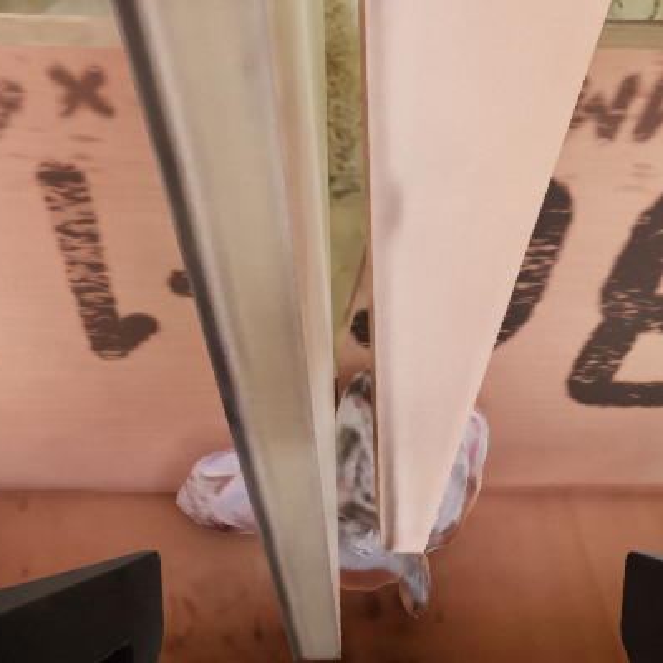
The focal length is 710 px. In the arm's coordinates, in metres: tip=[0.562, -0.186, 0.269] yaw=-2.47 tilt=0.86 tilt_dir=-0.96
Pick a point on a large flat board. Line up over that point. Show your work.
Large flat board: pixel (236, 145)
Going straight down, the gripper lands: below the image
Error right in the image: about -0.025 m
Error up in the image: about 0.051 m
Image right, in the arm's axes = (cos(yaw), sin(yaw)) = (cos(-2.47), sin(-2.47)) = (-0.783, -0.622)
Image up, in the arm's axes = (-sin(yaw), cos(yaw)) = (0.622, -0.783)
Move = error right * image right + error up * image up = -0.025 * (-0.783, -0.622) + 0.051 * (0.622, -0.783) = (0.051, -0.024) m
Target = tip + move = (0.562, -0.186) + (0.051, -0.024) = (0.613, -0.210) m
Distance to move = sqrt(0.051^2 + (-0.024)^2) = 0.056 m
Lined up already (within 0.02 m)? 0.056 >= 0.02, so no
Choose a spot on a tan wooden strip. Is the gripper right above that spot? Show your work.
Tan wooden strip: pixel (469, 212)
Going straight down, the gripper lands: below the image
Error right in the image: about 0.009 m
Error up in the image: about 0.044 m
Image right, in the arm's axes = (cos(yaw), sin(yaw)) = (cos(-2.47), sin(-2.47)) = (-0.783, -0.622)
Image up, in the arm's axes = (-sin(yaw), cos(yaw)) = (0.622, -0.783)
Move = error right * image right + error up * image up = 0.009 * (-0.783, -0.622) + 0.044 * (0.622, -0.783) = (0.020, -0.040) m
Target = tip + move = (0.562, -0.186) + (0.020, -0.040) = (0.582, -0.226) m
Distance to move = sqrt(0.020^2 + (-0.040)^2) = 0.045 m
Lined up (within 0.02 m)? 0.045 >= 0.02, so no
